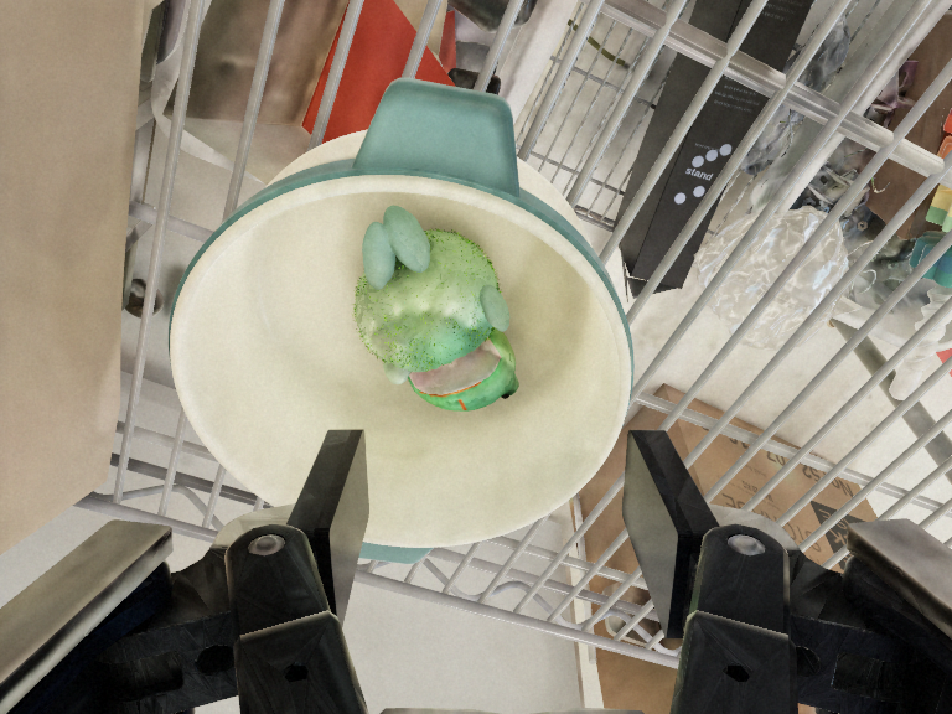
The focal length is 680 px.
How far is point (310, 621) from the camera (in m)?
0.078
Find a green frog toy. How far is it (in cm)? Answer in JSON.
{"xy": [419, 288], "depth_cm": 20.1}
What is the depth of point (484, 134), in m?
0.151
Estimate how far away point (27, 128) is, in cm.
17.4
